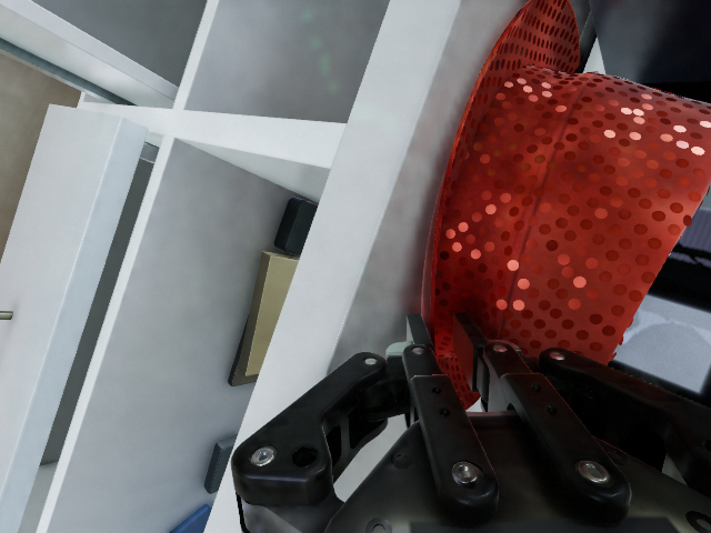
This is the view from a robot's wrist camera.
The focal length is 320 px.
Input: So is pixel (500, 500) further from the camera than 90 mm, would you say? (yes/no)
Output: No
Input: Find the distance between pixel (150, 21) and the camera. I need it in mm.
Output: Approximately 424 mm
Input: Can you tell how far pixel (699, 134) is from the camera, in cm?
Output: Approximately 13.2 cm
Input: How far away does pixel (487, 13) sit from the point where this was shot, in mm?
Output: Approximately 132 mm
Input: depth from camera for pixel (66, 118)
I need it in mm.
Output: Approximately 342 mm
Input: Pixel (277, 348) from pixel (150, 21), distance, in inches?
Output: Approximately 19.4 in
